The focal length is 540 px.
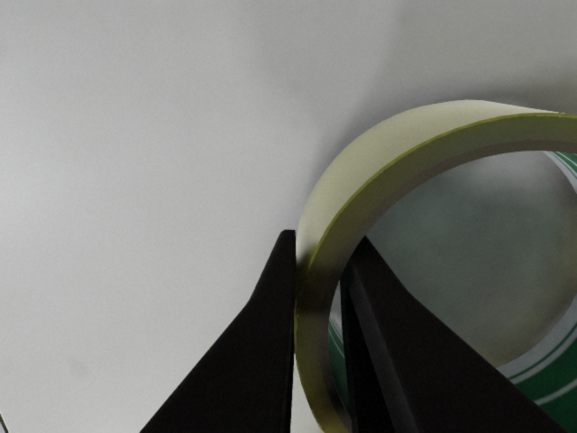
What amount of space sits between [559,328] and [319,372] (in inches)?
3.38

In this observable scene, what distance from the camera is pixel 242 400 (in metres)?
0.071

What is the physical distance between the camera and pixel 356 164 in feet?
0.394

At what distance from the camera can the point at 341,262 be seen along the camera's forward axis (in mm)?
106

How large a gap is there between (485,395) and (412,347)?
0.49 inches

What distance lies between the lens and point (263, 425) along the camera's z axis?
0.067 meters

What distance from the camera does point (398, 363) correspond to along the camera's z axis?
7.4cm

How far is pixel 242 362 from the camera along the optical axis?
7.8 cm

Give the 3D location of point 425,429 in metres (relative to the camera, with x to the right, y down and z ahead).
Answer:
(0.016, 0.025, 0.062)

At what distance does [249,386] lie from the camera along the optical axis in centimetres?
7.3

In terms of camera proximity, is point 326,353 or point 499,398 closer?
point 499,398

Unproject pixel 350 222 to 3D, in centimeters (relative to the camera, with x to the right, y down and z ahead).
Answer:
(1.2, 0.1, 10.4)

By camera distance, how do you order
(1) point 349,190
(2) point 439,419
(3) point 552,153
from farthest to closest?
(3) point 552,153
(1) point 349,190
(2) point 439,419

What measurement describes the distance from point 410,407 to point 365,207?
0.045 meters

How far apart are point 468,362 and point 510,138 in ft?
0.150

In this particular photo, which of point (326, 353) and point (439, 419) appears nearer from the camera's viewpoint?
point (439, 419)

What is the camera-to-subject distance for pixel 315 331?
11.0cm
